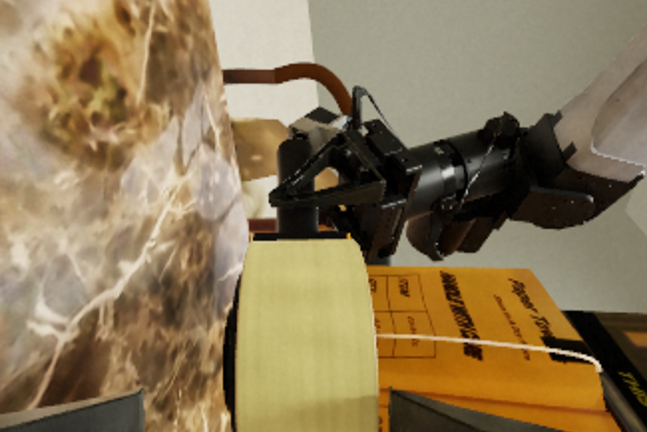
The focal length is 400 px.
Question: Report the horizontal and vertical correction that brings the gripper in line with pixel (556, 160). (in centimeters) Return JSON. Count right and down as positive.
Answer: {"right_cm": 21.2, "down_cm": -10.1}

Question: what's the forward distance to pixel (353, 160) from the fingertips along the gripper's axis
(in centimeters) Return JSON.
Answer: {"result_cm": 16.6}

Question: how much to nudge the hand left or right for pixel (353, 160)
(in centimeters) Return JSON. Positive means right.
Answer: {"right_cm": 5.6}

Question: How much up or down, in tool terms, separates the jaws' aim from pixel (353, 160) in centimeters? Return JSON. Positive means down.
Answer: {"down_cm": -10.0}

Question: How far must the jaws travel forward to reach the level of pixel (556, 160) in centimeters? Return JSON.
Answer: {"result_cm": 17.8}

